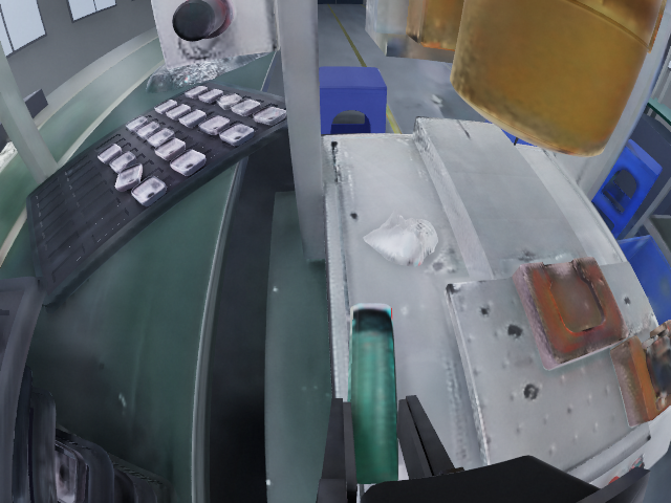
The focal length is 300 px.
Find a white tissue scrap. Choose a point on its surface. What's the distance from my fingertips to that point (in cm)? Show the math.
Where the fingertips would meet: at (373, 414), depth: about 10.3 cm
White tissue scrap: at (408, 237), depth: about 23.0 cm
Ahead = object depth - fingertip depth = 23.0 - 10.3 = 12.7 cm
Right of the fingertips: about 4.2 cm
Down from the fingertips: about -7.4 cm
Total distance = sqrt(ahead^2 + right^2 + down^2) = sqrt(12.7^2 + 4.2^2 + (-7.4)^2) = 15.3 cm
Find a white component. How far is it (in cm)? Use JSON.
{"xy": [179, 162], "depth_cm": 33.0}
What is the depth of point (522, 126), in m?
0.072
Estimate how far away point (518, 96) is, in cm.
6.8
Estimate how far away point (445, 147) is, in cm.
29.1
